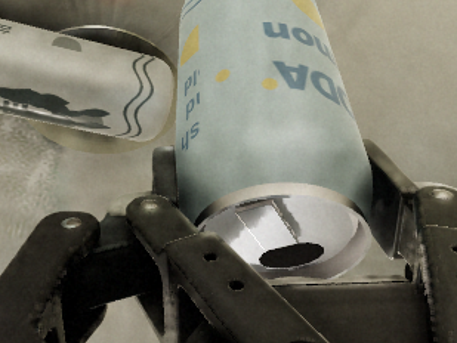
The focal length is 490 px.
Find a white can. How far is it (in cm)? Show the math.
Position in the image: (144, 95)
Opposite edges: (9, 115), (27, 25)
Size in the image = sqrt((27 - 9)^2 + (115 - 25)^2) = 92 px
Physical size: about 5.0 cm
Depth = focal length * physical size / size in the image = 490 * 5.0 / 92 = 26.6 cm
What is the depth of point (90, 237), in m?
0.11
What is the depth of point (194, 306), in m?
0.10
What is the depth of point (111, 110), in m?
0.27
